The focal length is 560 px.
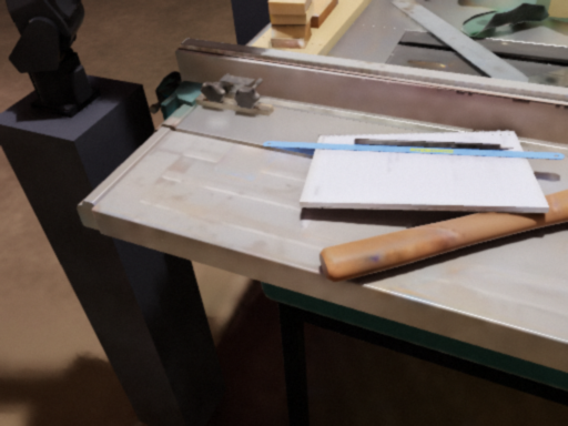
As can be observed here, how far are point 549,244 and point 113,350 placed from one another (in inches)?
31.37

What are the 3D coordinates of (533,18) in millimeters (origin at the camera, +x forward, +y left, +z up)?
(779, -347, 271)

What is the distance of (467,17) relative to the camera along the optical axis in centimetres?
82.3

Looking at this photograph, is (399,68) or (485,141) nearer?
(485,141)

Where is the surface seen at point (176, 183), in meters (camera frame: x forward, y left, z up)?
(0.580, 0.111, 0.030)

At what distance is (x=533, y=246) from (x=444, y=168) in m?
0.109

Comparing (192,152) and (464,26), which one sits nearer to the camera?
(192,152)

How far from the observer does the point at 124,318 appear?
91.6 centimetres

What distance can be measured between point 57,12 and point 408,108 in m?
0.404

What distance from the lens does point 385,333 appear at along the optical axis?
79.7cm

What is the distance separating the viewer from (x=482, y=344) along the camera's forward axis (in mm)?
442

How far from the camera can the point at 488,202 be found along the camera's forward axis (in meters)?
0.478

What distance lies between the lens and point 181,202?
0.556 metres

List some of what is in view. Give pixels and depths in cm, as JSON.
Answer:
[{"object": "blue hacksaw blade", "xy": [482, 153], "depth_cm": 54.4}, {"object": "black pencil", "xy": [357, 141], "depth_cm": 58.6}, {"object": "small wood block", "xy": [300, 42], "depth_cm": 74.7}, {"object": "metal rip fence", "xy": [397, 93], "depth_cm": 61.8}]

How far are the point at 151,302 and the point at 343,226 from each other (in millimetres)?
483

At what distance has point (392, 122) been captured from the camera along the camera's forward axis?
63.8 cm

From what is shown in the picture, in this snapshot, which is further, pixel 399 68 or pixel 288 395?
pixel 288 395

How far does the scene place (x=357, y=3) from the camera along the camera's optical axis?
2.788ft
